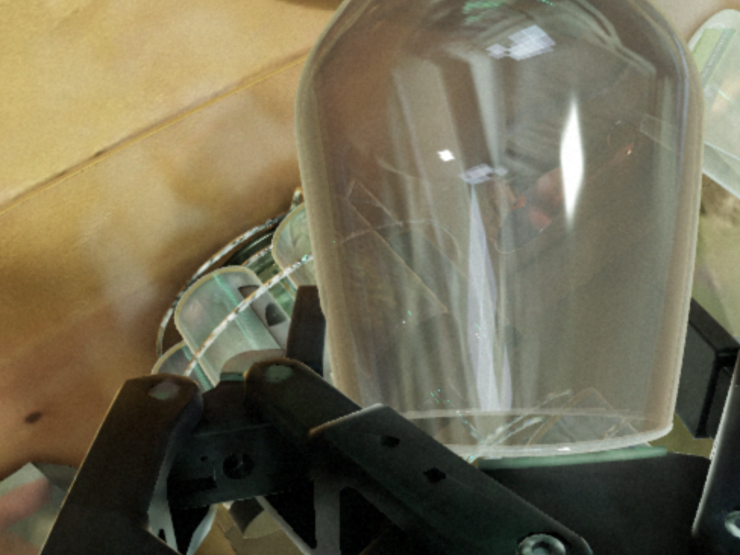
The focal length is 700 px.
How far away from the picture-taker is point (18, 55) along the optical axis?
7.30 inches

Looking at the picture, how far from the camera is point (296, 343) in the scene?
0.429 ft

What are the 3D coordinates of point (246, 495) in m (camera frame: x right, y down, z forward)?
(-0.021, 0.038, 0.116)

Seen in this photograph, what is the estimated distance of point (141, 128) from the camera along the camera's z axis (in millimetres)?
237

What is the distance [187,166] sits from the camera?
26.4 cm

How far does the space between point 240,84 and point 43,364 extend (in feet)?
0.512

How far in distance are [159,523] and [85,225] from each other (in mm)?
189

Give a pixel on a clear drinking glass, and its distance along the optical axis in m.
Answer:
(489, 237), 0.110 m

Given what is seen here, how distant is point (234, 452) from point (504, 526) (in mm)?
52

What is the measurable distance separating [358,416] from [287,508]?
3.2 centimetres

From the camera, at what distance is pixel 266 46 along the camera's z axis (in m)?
0.245

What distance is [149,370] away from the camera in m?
0.347

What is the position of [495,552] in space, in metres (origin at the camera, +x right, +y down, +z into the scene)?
(0.013, 0.030, 0.071)

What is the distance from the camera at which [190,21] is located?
0.217 meters

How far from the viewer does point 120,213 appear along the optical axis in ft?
0.851
